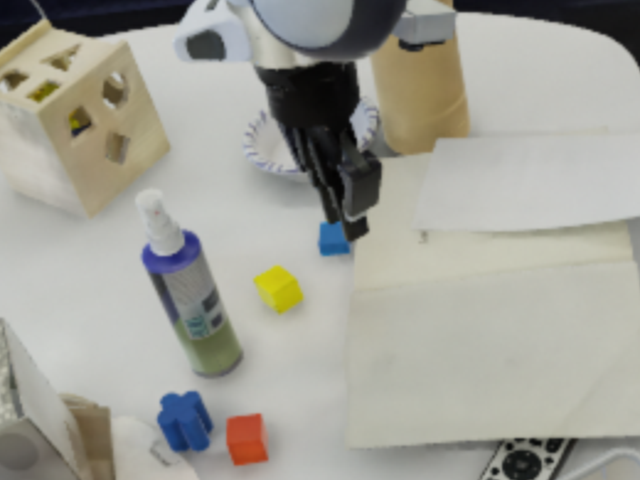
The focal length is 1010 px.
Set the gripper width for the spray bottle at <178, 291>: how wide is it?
Around 50 millimeters.
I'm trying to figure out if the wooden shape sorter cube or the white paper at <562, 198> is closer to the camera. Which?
The white paper.
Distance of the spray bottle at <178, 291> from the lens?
Around 836 millimeters.
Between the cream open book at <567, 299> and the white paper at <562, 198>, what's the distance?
Around 123 millimeters.
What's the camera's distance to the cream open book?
Around 841 millimeters.
